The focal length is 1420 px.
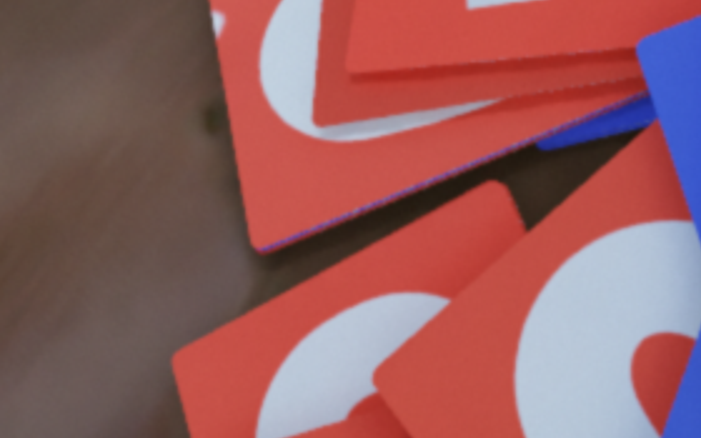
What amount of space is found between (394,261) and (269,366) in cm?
3.3

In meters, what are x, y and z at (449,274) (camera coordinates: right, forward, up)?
(0.019, 0.275, -0.011)

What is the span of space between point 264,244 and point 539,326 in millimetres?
74

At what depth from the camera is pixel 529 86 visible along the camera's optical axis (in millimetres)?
278

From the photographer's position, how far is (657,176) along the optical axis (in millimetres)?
244

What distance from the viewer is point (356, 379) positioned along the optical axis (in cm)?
27.5

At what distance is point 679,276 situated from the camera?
0.235m

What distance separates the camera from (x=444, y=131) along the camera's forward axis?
286mm

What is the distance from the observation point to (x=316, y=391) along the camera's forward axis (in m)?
0.278

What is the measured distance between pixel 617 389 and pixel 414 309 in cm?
5.4

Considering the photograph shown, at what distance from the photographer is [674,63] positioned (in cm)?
24.5

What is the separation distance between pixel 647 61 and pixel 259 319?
9.5cm

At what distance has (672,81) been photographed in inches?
9.59

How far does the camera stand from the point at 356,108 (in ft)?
0.967

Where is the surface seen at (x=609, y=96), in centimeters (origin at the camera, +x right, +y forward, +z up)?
(4.9, 27.2, 2.3)

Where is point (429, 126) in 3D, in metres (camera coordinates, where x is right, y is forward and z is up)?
(0.016, 0.288, 0.019)
